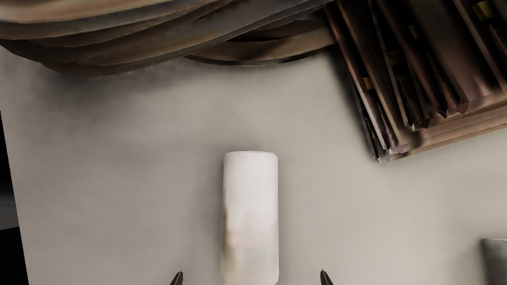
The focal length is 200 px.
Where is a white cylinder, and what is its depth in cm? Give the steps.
Pixel: (251, 204)
Opposite edges: (221, 218), (277, 218)
Span in pixels = 277 - 221 = 56 px
Physical span ~ 3.4 cm
Distance from the camera = focal length * physical span / span in pixels = 200 * 3.4 / 56 = 12.1 cm
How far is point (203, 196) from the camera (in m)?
0.149
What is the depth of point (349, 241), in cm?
14.4
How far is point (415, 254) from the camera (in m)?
0.142
